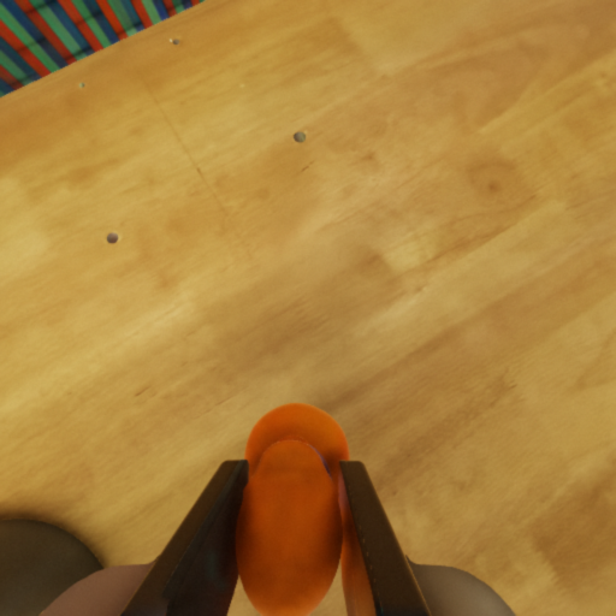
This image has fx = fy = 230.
**how far apart the spot at pixel [307, 219] and the orange toy seen at [298, 456]
Use cm. Reply in plain English.**
The distance is about 15.2 cm.

**The spot at pixel [510, 542] and the orange toy seen at [298, 456]: which one is nearer to the camera? Reply in plain English.**
The orange toy seen at [298, 456].

**Report the depth value at the spot at pixel [271, 369]. Use cm. Reply in plain English.**
15.1 cm.

**Could you estimate how far the spot at pixel [597, 255] is from the camera (cm)? Reply in plain English.**
Around 16.3 cm.

**From the camera's point of view, is the spot at pixel [349, 430] or the spot at pixel [52, 166] farther away? Reply in plain English.**
The spot at pixel [52, 166] is the farther one.

**The spot at pixel [347, 218] is how far from the camera (cm)? Reply in plain English.**
The spot at pixel [347, 218] sits about 16.7 cm away.

**The spot at pixel [307, 219] — depth (cm)? Reply in plain English.**
16.6 cm, roughly.

